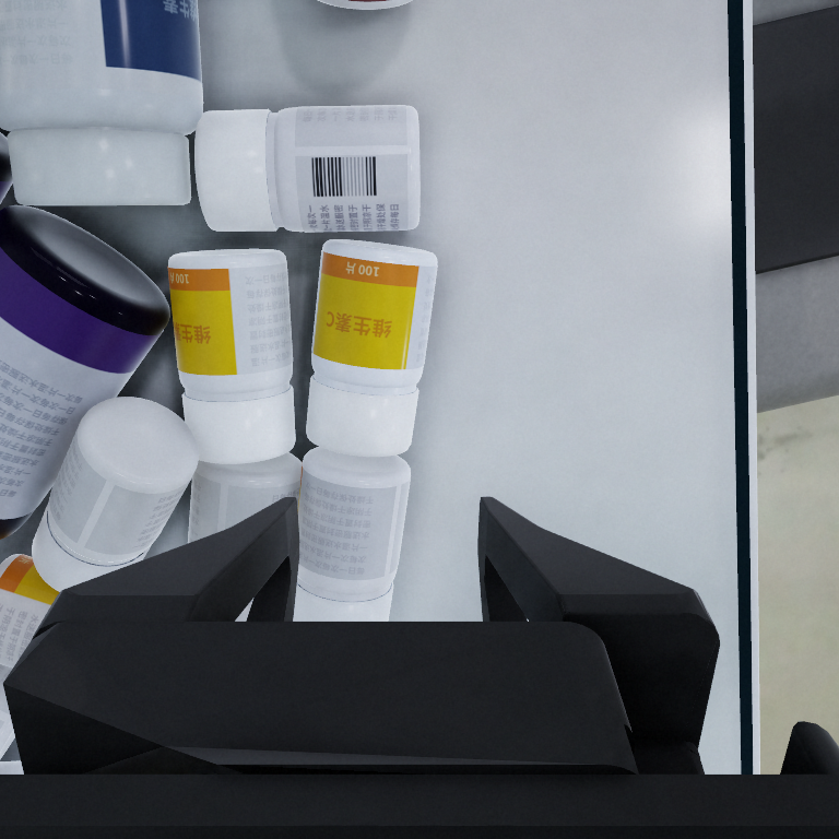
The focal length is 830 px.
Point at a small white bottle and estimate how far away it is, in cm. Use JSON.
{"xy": [133, 504], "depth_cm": 20.3}
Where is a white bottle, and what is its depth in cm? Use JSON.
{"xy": [398, 294], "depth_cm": 20.6}
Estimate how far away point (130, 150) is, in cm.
18.5
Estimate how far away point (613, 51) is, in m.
0.219
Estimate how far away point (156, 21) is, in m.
0.179
